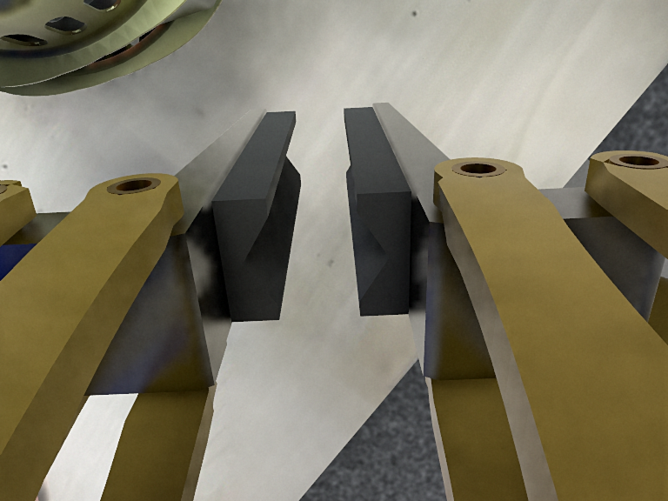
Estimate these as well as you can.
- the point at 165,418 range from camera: 6.1 cm
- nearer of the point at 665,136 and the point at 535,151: the point at 535,151
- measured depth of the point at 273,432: 21.4 cm
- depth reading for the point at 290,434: 21.5 cm
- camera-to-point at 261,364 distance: 20.9 cm
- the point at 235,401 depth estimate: 21.2 cm
